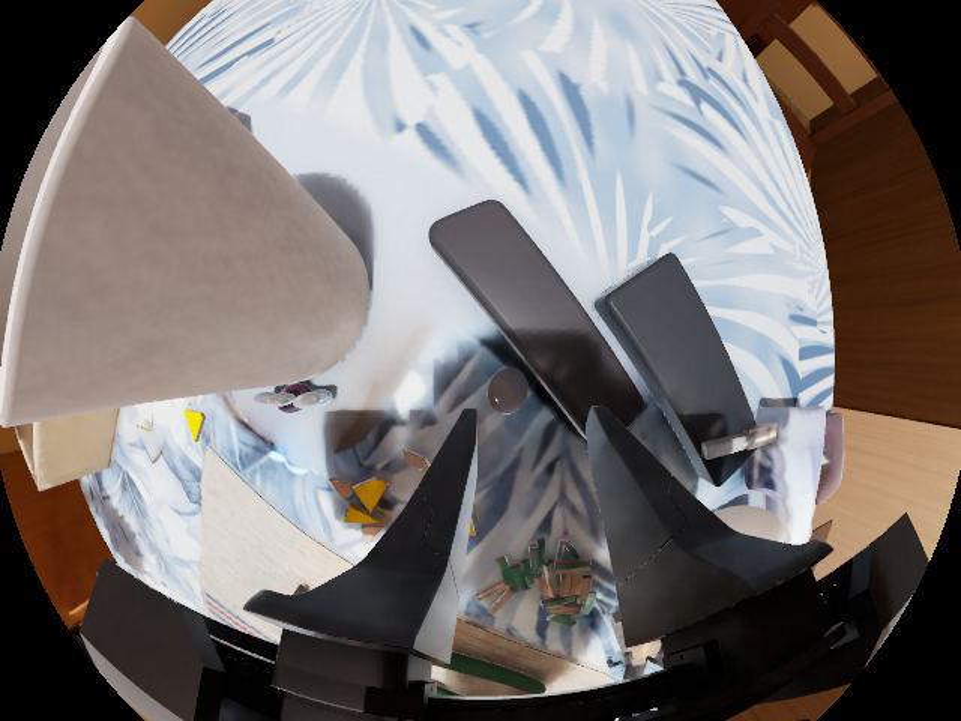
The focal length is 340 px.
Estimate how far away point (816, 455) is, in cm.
12.8
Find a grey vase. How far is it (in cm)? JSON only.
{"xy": [182, 250], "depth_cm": 4.2}
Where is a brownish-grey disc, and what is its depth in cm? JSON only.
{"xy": [500, 386], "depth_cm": 15.4}
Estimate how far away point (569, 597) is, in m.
0.164
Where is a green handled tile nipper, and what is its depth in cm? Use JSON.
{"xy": [481, 669], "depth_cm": 15.2}
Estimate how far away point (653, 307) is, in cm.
14.1
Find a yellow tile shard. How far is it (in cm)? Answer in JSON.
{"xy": [368, 491], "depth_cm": 15.8}
